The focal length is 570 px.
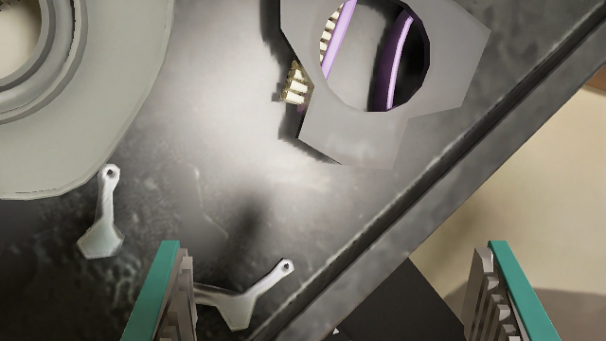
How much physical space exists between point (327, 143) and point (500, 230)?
1.17 metres

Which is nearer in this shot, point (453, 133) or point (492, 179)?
point (453, 133)

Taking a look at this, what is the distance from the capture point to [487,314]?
0.12 m

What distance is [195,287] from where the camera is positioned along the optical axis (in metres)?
0.27

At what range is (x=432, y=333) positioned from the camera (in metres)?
0.88

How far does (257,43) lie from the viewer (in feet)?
0.89

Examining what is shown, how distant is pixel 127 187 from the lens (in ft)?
0.87

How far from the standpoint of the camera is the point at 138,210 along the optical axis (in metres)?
0.27

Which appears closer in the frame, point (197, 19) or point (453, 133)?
point (197, 19)

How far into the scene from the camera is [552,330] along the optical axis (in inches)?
4.30

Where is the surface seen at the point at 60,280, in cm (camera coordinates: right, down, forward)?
(-11.1, 5.1, 26.3)

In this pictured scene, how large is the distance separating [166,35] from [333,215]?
0.14 metres

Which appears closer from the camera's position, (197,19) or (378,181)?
(197,19)

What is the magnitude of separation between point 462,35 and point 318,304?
0.14 m

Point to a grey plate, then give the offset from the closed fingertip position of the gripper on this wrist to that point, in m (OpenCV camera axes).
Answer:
[452, 74], offset (0.063, -0.071, 0.130)

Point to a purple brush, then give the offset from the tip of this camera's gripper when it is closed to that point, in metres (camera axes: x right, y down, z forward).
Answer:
(383,74), offset (0.032, -0.073, 0.140)

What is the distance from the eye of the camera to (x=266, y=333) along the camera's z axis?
11.09 inches

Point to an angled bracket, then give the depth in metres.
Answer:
[240,302], 0.280 metres

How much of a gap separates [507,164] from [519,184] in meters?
0.06

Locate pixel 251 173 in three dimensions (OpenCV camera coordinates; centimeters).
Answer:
(-2.5, 0.2, 27.8)
